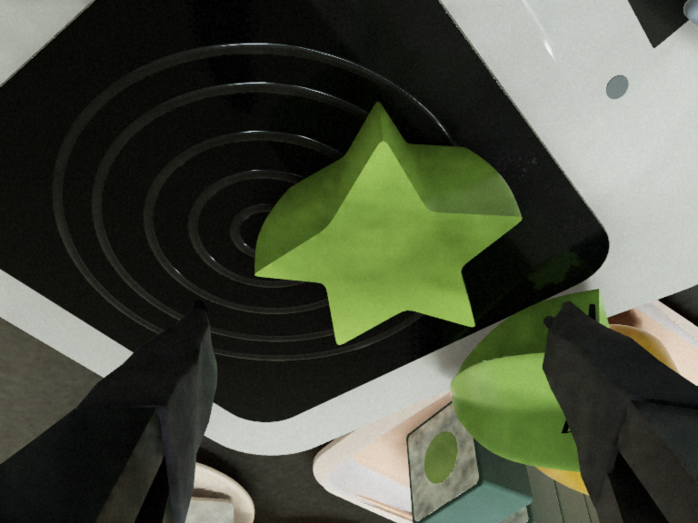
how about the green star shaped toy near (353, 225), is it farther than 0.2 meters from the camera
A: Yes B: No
B
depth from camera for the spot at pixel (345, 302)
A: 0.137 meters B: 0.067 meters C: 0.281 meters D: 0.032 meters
A
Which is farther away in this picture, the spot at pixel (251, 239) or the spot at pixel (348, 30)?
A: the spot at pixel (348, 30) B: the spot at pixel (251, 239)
B
